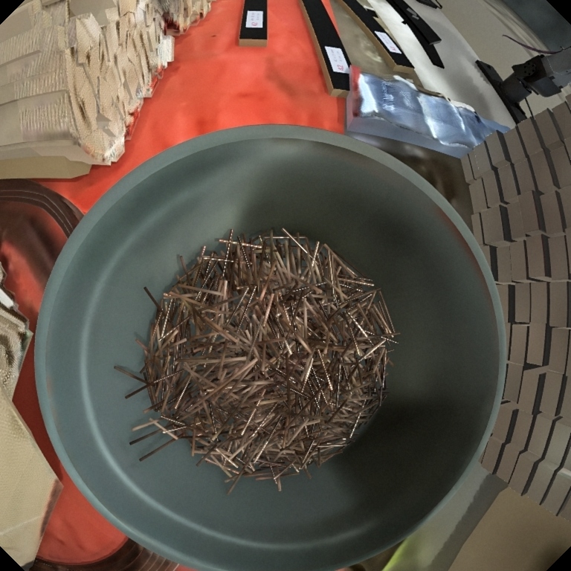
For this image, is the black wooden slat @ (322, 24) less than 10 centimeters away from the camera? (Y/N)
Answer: N
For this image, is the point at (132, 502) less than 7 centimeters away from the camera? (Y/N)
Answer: N
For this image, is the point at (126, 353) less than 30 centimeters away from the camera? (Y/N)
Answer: Y
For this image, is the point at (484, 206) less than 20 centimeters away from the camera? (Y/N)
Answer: N
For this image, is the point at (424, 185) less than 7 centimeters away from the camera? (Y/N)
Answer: N
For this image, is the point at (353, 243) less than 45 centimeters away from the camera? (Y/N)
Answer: Y
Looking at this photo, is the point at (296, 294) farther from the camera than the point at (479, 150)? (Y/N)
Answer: N
